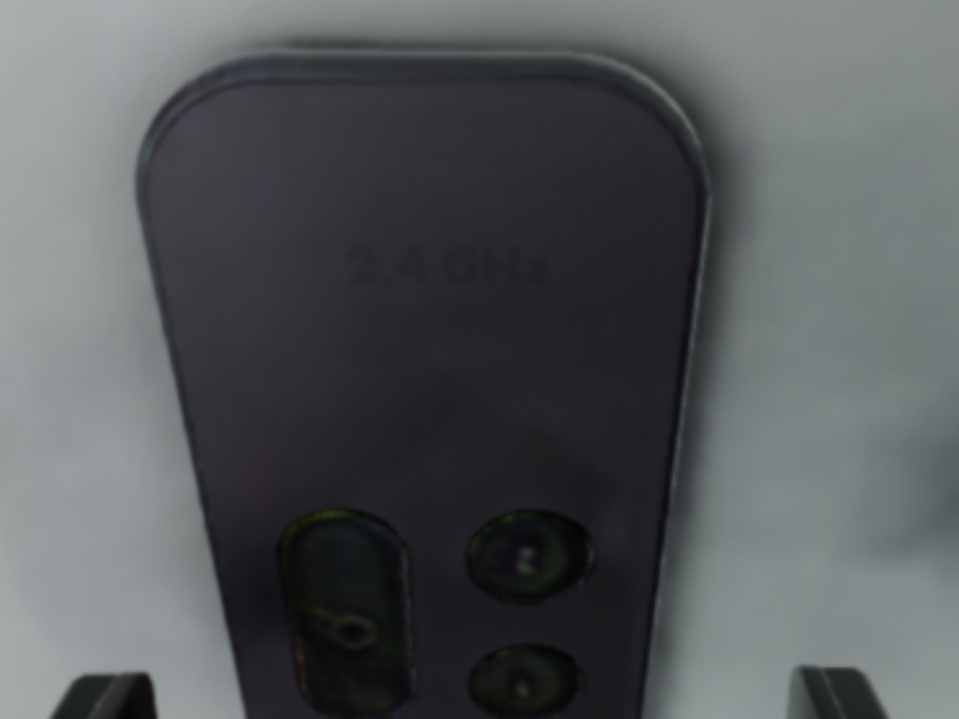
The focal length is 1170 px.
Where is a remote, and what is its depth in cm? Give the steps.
Location: (496, 403)
Edge pixels: (201, 519), (669, 519)
Size in pixels = 669 - 201 = 468 px
Actual size ~ 4.6 cm
Depth = focal length * actual size / size in pixels = 1170 * 4.6 / 468 = 11.5 cm
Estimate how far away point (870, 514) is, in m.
0.125
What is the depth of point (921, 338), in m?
0.111
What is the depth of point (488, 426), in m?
0.108
